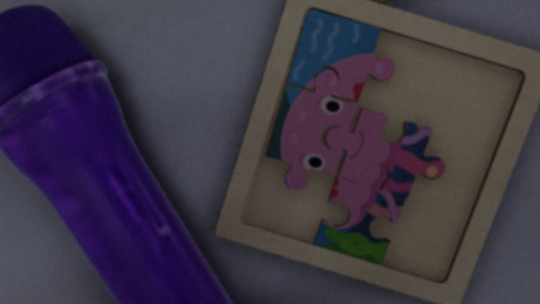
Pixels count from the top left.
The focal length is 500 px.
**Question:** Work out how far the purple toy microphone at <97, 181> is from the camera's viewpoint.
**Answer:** 17.5 cm

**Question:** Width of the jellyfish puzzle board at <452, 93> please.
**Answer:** 10.9 cm

